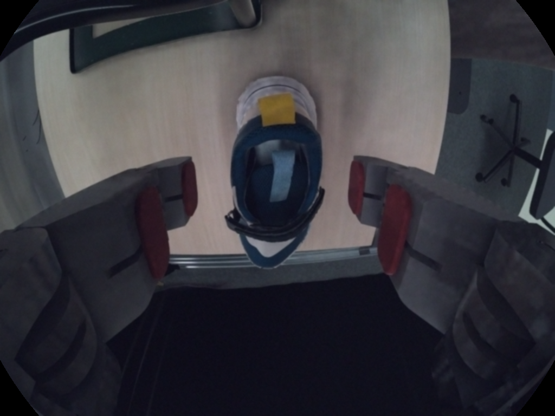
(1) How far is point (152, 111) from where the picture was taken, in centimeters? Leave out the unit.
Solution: 20.5
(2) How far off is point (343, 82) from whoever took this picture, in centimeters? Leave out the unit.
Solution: 19.7
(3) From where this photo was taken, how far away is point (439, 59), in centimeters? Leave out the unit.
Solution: 17.1
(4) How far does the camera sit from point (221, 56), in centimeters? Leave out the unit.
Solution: 18.0
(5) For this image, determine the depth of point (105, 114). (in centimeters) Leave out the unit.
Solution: 19.8
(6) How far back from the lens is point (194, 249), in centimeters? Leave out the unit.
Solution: 31.4
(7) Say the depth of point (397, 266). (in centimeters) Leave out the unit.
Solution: 6.4
